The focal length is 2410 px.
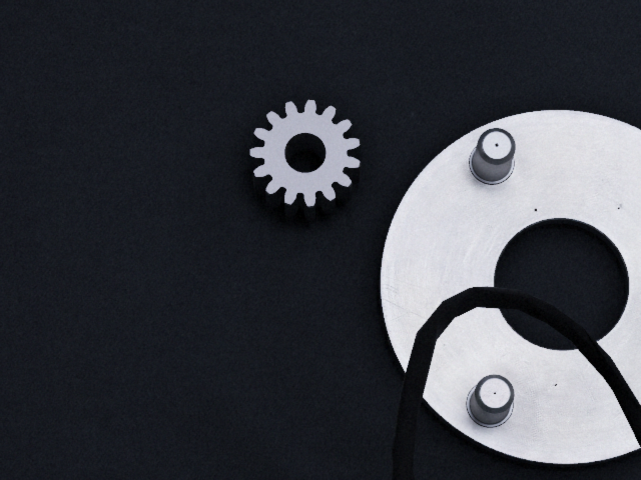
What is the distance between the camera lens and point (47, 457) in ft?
2.967

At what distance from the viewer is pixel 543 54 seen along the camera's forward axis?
3.086 ft

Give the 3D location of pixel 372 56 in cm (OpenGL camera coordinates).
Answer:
(2.0, 7.2, -94.0)

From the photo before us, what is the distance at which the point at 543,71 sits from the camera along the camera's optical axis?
93.9 cm

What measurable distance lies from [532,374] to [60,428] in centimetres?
17.8

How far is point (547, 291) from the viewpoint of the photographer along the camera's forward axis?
0.919 meters

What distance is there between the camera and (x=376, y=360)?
35.95 inches

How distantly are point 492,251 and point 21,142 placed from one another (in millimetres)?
186

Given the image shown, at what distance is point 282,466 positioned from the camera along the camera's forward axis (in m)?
0.904

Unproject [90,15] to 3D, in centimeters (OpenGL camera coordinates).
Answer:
(-9.0, 8.8, -94.3)

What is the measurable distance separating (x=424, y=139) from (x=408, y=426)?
13.35 inches

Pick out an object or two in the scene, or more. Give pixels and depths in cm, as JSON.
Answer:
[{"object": "metal gear", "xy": [342, 149], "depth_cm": 90.6}]

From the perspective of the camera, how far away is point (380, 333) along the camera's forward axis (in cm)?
91.5

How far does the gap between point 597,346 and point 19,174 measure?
0.284m

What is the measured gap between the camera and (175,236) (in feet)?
3.030
